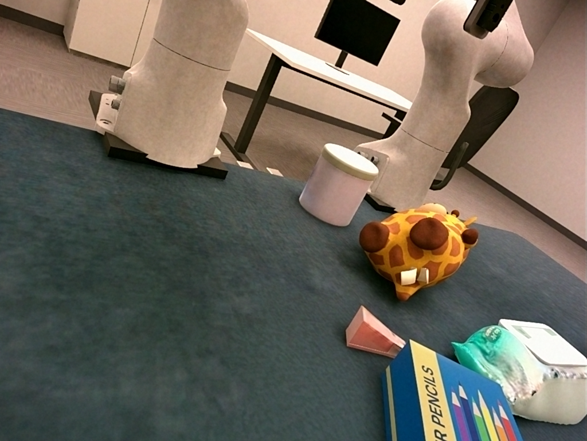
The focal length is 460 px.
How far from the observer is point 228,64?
616 millimetres

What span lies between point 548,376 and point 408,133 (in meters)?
0.525

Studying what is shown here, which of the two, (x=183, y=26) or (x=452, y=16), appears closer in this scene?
(x=183, y=26)

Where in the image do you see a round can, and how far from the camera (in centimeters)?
[341, 200], 70.8 centimeters

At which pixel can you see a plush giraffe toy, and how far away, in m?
(418, 253), 0.565 m

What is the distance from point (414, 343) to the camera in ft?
1.407

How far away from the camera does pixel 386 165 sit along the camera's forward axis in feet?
2.953

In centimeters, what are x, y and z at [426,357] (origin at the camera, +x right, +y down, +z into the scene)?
(12.0, 12.4, 41.6)

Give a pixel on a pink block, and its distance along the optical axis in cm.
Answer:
(364, 326), 45.8 cm

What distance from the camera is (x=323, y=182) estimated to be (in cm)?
70.7

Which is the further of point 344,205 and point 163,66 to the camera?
point 344,205

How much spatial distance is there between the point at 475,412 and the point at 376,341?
118mm

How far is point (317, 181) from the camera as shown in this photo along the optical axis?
71.5 centimetres

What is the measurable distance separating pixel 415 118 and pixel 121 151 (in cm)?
54.5

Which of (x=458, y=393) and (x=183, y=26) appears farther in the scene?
(x=183, y=26)

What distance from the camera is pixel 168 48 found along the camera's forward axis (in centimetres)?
58.3

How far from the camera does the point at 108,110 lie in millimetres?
681

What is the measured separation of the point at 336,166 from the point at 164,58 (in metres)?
0.280

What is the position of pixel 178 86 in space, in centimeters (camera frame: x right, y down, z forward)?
(-14.8, -17.2, 59.4)

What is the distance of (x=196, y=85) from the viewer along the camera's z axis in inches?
23.57
